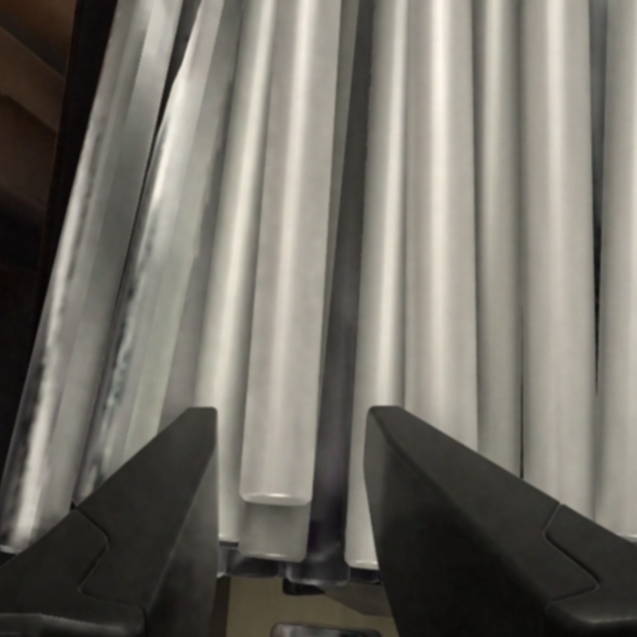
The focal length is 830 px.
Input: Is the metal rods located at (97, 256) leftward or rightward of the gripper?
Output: Left.
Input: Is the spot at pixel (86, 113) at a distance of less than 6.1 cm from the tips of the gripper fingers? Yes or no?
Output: No
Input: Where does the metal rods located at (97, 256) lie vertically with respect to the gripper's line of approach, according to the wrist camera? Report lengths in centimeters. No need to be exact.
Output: Move 1 cm up.
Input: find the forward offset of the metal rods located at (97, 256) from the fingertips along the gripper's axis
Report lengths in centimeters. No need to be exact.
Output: Something like 5 cm.
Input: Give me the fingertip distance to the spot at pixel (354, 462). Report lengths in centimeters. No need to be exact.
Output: 5 cm, roughly.
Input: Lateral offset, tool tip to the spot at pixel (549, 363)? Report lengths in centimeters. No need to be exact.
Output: Close to 5 cm right.
